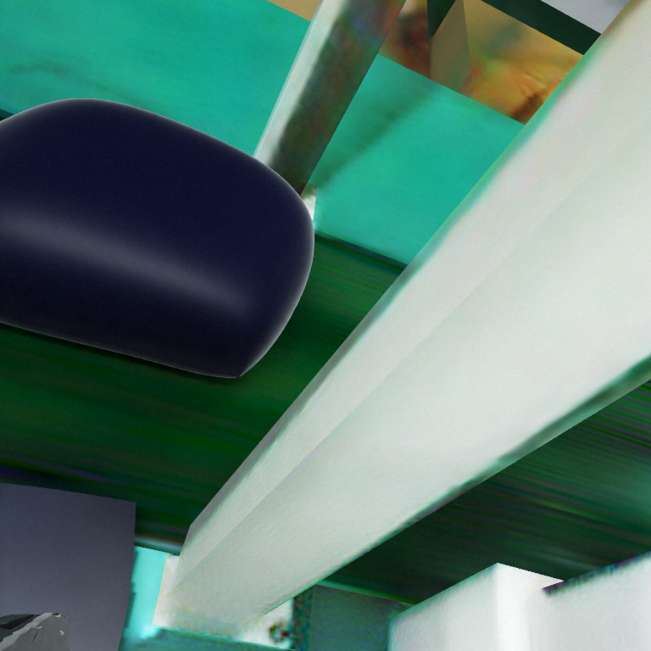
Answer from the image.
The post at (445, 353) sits 18.1 cm from the camera.
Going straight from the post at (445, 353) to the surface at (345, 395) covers 5.5 cm.
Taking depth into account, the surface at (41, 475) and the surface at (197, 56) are 49.6 cm apart.
